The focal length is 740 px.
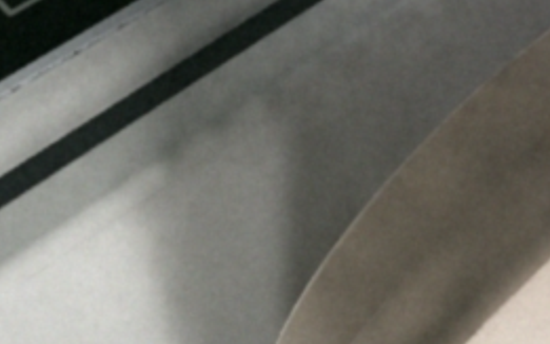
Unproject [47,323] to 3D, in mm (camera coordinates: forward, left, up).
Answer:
(104, 33, -22)

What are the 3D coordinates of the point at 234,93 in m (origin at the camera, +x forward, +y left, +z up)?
(0.104, 0.006, 0.010)

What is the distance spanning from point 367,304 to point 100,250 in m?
0.05

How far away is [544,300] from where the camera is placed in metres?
0.17

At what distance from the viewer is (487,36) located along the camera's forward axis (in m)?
0.13

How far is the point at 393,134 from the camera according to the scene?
135 mm

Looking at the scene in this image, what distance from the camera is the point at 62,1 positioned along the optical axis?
115 millimetres

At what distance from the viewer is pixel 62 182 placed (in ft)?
0.32

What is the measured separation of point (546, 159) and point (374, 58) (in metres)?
0.07

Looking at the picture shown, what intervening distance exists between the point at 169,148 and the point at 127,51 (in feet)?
0.07

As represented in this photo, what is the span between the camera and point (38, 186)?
9.8 cm

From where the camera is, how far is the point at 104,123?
4.27 inches

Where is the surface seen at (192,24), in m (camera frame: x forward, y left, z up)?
(0.114, 0.012, 0.022)

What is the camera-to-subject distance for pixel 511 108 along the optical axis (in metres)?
0.06

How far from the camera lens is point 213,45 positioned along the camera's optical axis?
11.5 centimetres
